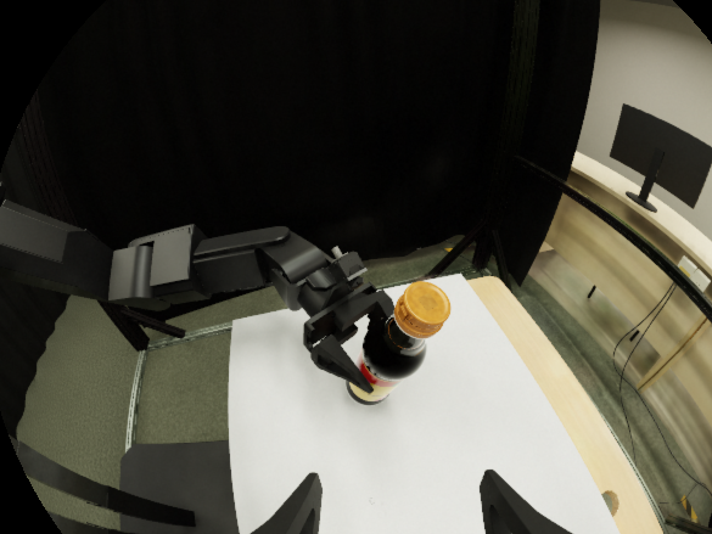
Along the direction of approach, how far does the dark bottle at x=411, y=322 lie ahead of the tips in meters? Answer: 0.126 m
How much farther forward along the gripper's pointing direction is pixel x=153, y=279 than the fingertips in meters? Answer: 0.237 m
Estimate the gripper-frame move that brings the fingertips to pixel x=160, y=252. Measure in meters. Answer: 0.353 m left, then 0.061 m up, then 0.260 m forward
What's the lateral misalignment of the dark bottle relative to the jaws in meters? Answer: 0.012 m right
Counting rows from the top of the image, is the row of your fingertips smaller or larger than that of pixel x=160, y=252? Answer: larger
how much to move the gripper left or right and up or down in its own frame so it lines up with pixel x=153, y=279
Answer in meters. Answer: 0.354 m left, then 0.025 m up
